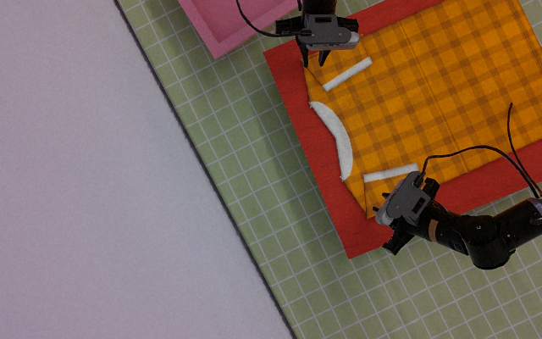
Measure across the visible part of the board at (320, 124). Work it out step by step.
Real size ~ 43.1 cm
Opposite edges: (286, 42), (372, 250)
Size in the image = sqrt((372 - 286)**2 + (250 - 42)**2) = 225 px
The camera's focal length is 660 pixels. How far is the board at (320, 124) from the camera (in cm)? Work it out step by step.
Depth = focal length * real size / size in the image = 660 * 43.1 / 225 = 126.4 cm
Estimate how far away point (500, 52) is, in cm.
124.4
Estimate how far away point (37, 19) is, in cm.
74.2
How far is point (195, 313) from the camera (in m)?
0.73
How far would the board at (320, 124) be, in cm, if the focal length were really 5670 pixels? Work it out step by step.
Depth = focal length * real size / size in the image = 5670 * 43.1 / 225 = 1086.1 cm
